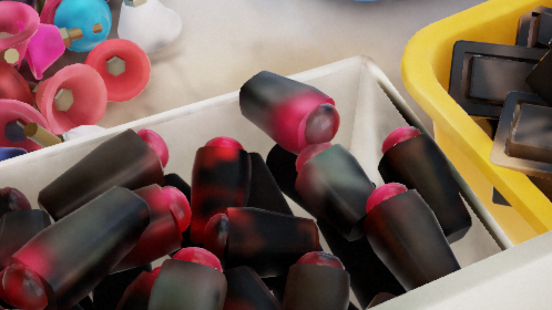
What's the camera depth reading for pixel (474, 238)? Measure in centimetres.
Answer: 28.1 centimeters
Can you measure pixel (506, 161) to pixel (379, 131)? Measure in centimetres.
Answer: 4.8 centimeters
How far away does pixel (379, 131) sit from the point where this was shot? Measure in centimetres.
Answer: 31.7 centimeters
